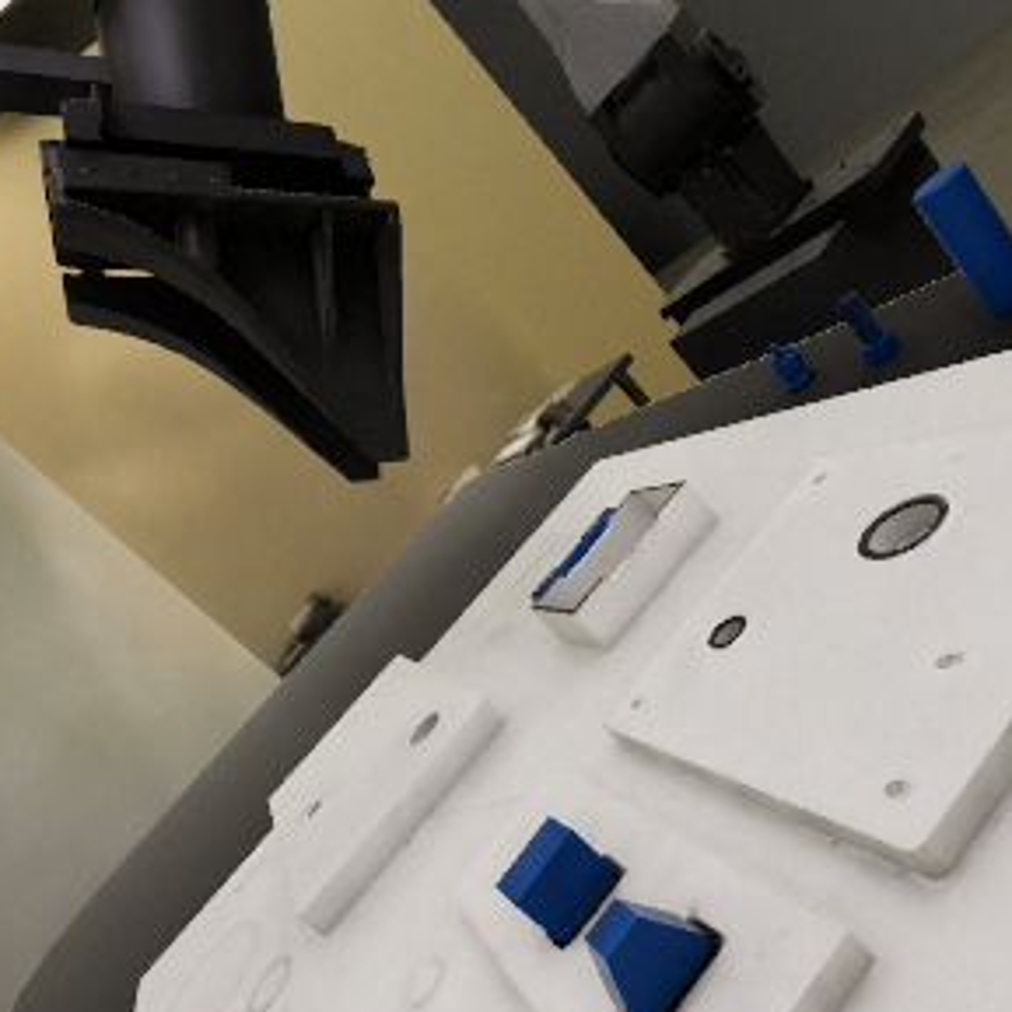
Operator: How much is the width of the small blue block at pixel (635,961)? Use millimeters. Answer in a sentence.
Robot: Measured across, the small blue block at pixel (635,961) comes to 19 mm.
Operator: Work out whether the blue peg at pixel (1006,288) or the small blue block at pixel (635,961) is the more distant one. Answer in a sentence.
Robot: Of the blue peg at pixel (1006,288) and the small blue block at pixel (635,961), the one with the larger depth is the blue peg.
